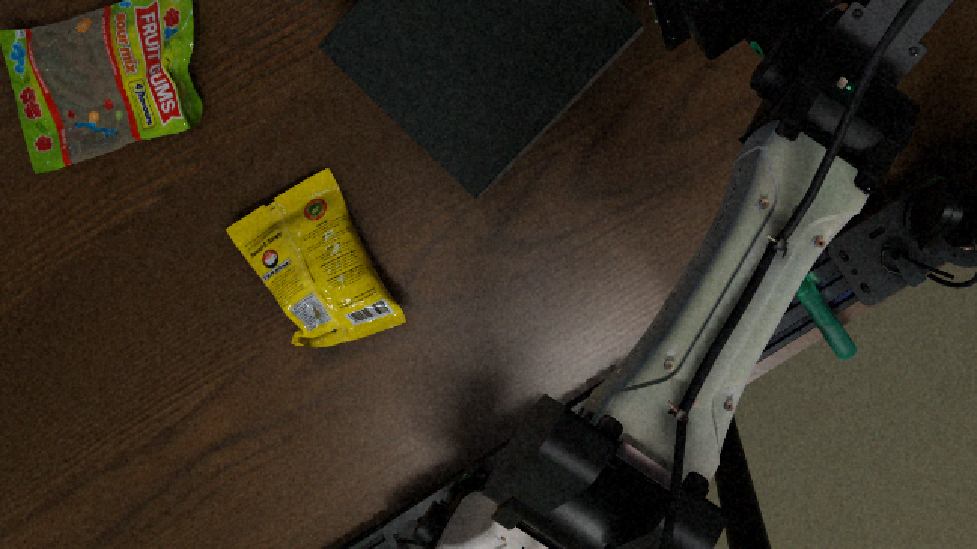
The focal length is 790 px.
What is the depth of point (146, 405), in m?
0.79
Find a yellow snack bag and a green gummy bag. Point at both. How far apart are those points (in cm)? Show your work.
Yellow snack bag: at (297, 230), depth ~ 73.6 cm
Green gummy bag: at (128, 71), depth ~ 72.1 cm
Difference in the image plane ~ 20.9 cm
Depth difference = 73.6 - 72.1 = 1.5 cm
Distance = sqrt(difference in the image plane**2 + depth difference**2) = sqrt(20.9**2 + 1.5**2) = 21.0 cm
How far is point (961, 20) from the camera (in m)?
0.70
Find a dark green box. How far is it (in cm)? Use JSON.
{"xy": [456, 42], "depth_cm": 64.8}
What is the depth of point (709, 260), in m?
0.39
